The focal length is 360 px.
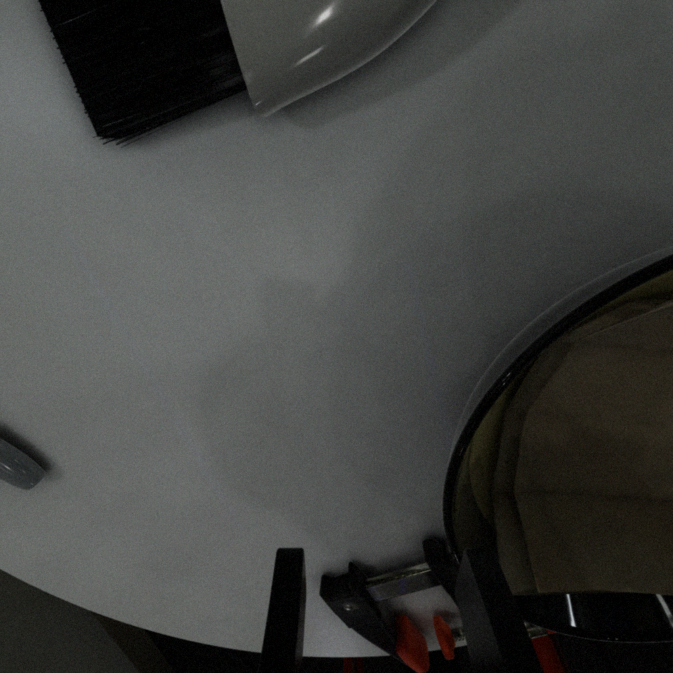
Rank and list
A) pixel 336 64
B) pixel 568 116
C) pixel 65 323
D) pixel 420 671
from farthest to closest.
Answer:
1. pixel 420 671
2. pixel 65 323
3. pixel 568 116
4. pixel 336 64

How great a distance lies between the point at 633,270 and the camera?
102 mm

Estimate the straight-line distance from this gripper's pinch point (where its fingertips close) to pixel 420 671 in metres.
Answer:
0.25

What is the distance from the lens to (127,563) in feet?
0.85

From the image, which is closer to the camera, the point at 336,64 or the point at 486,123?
the point at 336,64

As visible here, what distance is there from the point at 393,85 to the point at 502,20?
41mm

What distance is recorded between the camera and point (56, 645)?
1227mm

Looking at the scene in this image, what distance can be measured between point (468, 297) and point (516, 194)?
0.151ft

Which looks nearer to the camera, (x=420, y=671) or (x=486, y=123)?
(x=486, y=123)

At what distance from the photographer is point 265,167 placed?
0.15 m

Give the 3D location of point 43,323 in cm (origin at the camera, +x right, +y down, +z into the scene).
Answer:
(-14.6, -0.7, 17.9)

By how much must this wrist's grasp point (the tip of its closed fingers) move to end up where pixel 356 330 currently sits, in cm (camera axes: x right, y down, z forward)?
(-0.3, -6.7, 7.4)

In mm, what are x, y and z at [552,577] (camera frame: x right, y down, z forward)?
(95, 106, 159)

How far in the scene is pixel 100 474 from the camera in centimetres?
22.3

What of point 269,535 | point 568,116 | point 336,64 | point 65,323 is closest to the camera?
point 336,64

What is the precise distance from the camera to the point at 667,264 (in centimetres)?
9.7

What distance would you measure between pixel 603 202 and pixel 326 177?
114 mm

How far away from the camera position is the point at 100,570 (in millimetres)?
264

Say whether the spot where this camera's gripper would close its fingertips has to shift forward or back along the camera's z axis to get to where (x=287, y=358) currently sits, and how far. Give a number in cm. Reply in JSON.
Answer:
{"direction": "forward", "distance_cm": 8.2}

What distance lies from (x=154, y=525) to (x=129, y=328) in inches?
5.74

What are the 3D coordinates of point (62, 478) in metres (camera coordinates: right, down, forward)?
(-0.172, 0.089, 0.225)

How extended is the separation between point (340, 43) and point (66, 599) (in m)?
0.40

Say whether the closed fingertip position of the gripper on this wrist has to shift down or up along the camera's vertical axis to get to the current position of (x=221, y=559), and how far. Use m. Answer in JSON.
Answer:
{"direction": "down", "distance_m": 0.094}

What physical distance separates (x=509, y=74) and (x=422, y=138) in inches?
1.41

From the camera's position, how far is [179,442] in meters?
0.21

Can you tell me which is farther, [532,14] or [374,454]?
[374,454]

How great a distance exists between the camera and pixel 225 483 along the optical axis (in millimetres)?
223
